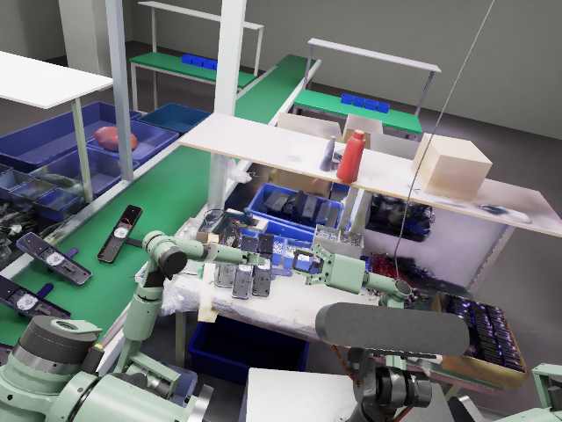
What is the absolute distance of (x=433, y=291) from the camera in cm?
147.3

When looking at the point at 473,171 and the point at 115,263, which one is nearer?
the point at 473,171

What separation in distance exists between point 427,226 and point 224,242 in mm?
760

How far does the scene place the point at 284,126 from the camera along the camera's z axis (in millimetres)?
2576

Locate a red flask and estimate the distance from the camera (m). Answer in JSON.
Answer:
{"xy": [349, 157], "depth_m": 1.062}

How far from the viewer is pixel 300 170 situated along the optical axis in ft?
3.654

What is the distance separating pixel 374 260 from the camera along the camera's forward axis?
148.6 centimetres

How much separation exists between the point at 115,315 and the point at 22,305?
0.248 metres

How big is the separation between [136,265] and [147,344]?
69.0 centimetres

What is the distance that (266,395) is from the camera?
0.459 m

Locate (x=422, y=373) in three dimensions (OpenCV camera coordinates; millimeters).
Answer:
(146, 167, 375)

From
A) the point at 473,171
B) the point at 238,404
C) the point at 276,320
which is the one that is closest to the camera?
the point at 473,171

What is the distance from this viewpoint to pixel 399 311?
37.6 cm

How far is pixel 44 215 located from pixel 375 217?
130.5 cm

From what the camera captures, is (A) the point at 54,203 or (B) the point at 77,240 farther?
(A) the point at 54,203

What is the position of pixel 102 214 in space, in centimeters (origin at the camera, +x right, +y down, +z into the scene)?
(-75.0, 1.7, 152.5)

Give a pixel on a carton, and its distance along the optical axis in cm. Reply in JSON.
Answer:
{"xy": [461, 160], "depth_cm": 105.8}

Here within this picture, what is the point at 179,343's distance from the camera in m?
1.557

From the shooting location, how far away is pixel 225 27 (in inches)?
48.61
